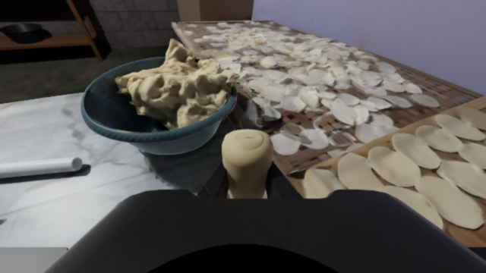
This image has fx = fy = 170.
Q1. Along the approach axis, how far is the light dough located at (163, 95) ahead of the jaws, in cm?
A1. 15.9 centimeters along the approach axis.

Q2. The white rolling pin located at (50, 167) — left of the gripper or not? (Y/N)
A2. Y.

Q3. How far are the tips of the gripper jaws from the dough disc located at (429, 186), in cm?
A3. About 23.2 centimeters straight-line.

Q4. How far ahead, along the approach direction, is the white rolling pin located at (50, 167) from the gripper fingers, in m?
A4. 0.069 meters from the fingertips.

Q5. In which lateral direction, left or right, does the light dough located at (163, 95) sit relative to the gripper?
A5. Left, I think.

